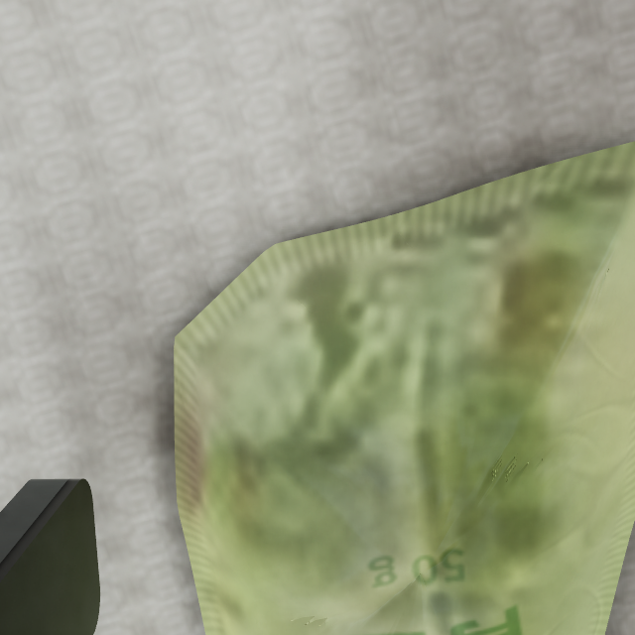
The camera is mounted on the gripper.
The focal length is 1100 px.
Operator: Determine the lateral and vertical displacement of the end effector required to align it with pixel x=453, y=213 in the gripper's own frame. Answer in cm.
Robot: right 0.6 / up 4.0
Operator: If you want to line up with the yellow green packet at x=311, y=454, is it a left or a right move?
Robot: left
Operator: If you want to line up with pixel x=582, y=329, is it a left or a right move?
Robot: right
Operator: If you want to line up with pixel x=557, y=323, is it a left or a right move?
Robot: right
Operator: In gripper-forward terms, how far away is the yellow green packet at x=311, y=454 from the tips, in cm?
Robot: 0.6
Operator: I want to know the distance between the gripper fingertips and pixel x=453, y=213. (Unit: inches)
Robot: 1.9
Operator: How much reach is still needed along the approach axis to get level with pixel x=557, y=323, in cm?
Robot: 1.0
